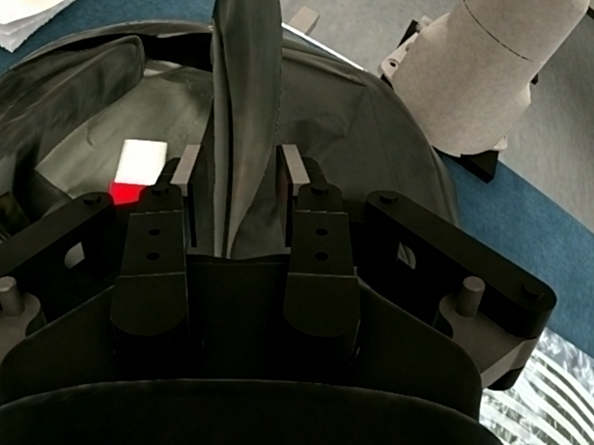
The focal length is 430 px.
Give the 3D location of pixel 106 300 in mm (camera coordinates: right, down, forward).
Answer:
(-35, 16, 75)

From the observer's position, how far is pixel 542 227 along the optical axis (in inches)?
18.38

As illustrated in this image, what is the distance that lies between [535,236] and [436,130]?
17.7cm

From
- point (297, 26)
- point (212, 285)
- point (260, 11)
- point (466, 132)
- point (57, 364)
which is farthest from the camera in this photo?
point (297, 26)

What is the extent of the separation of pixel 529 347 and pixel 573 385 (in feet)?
1.317

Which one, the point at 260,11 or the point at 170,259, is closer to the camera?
the point at 170,259

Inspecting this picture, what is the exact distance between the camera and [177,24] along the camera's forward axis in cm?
38.8

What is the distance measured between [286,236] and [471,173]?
0.395 m

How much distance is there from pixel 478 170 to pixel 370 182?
0.660ft

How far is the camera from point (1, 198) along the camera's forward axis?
27.8cm

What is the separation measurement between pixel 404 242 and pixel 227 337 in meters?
0.053

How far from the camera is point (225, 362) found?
65 millimetres

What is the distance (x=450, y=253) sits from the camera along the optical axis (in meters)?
0.093

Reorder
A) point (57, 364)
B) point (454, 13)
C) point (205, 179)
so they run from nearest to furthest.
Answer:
point (57, 364) < point (205, 179) < point (454, 13)

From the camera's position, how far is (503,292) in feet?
0.265

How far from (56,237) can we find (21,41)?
0.408m

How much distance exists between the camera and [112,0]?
42.6 cm

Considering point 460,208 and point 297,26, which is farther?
point 297,26

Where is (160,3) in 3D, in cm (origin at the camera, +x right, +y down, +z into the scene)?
(-15.8, -26.0, 44.5)

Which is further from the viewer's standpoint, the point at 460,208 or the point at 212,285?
the point at 460,208

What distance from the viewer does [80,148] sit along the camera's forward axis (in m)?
0.330

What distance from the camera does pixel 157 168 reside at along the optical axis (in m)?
0.333

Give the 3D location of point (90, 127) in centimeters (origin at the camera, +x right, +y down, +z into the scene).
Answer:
(-18.2, -8.1, 34.1)
